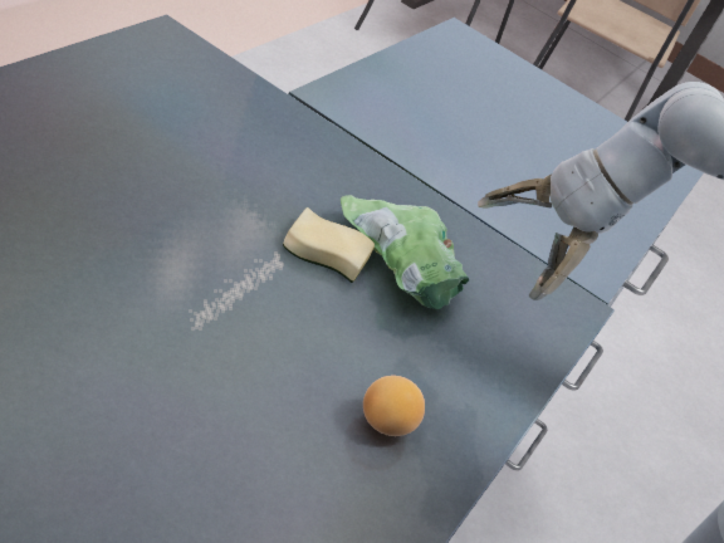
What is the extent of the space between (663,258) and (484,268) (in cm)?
52.9

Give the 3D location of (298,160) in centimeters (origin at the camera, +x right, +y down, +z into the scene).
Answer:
(-9.4, -16.5, 143.8)

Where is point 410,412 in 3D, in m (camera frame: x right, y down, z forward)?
(0.053, 0.154, 1.051)

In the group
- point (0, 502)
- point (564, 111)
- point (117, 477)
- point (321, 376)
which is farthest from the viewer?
point (564, 111)

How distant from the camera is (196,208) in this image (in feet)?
4.183

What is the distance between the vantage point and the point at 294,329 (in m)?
1.165

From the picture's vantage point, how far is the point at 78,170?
1252 millimetres

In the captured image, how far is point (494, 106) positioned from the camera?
1802 mm

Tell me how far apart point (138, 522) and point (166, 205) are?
480 mm

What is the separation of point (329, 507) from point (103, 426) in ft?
0.795

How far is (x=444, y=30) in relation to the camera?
77.91 inches

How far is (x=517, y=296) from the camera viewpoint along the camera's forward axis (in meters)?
1.367

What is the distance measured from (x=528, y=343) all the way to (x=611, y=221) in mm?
232

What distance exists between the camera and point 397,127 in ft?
5.326

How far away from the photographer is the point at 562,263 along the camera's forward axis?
45.36 inches

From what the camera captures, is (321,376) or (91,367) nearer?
(91,367)

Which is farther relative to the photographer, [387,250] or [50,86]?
[50,86]
